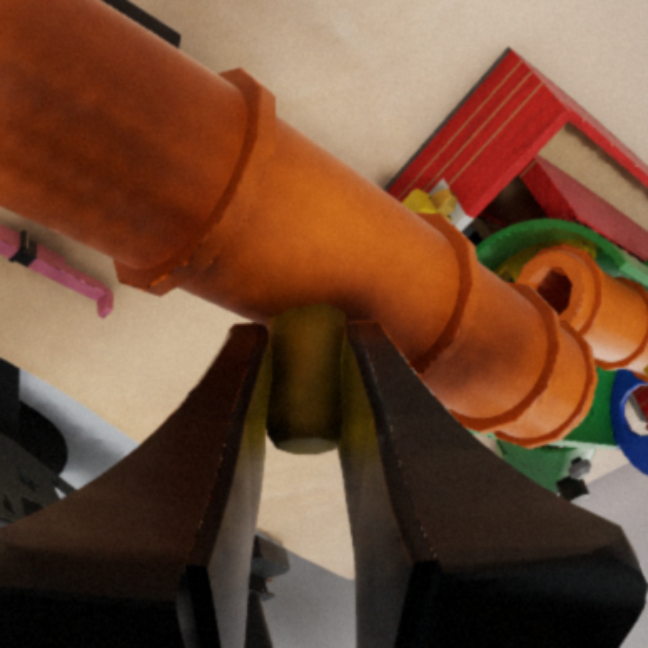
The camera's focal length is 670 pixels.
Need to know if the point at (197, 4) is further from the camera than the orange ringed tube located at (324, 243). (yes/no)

Yes

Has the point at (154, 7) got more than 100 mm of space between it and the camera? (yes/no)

Yes

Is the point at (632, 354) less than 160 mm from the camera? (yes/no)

No

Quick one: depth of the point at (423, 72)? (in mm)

277

